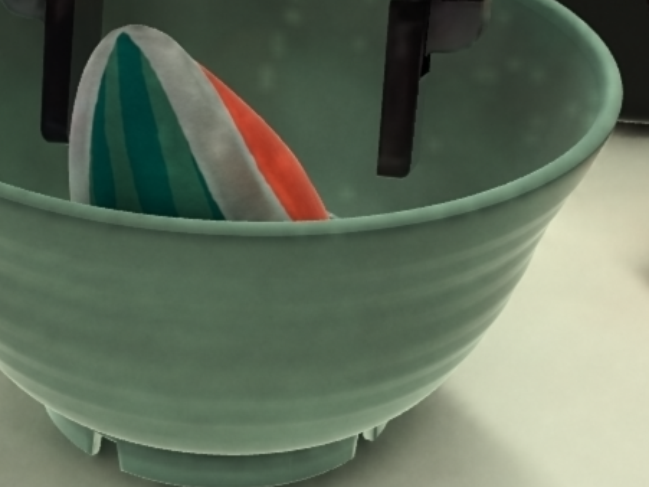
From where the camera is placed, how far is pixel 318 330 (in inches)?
13.95

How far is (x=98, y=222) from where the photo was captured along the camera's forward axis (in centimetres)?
33.0

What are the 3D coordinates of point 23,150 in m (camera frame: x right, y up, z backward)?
(-0.075, 0.023, -0.454)

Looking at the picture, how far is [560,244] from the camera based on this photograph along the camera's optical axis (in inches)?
20.44

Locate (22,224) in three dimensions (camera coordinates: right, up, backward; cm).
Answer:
(-5.6, 0.4, -33.9)

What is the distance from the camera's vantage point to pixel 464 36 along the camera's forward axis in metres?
0.383

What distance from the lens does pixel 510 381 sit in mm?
456

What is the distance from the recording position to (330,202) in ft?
1.558

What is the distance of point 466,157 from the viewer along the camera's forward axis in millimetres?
450

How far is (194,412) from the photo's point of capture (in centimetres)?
37.0

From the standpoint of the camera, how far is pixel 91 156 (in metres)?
0.341
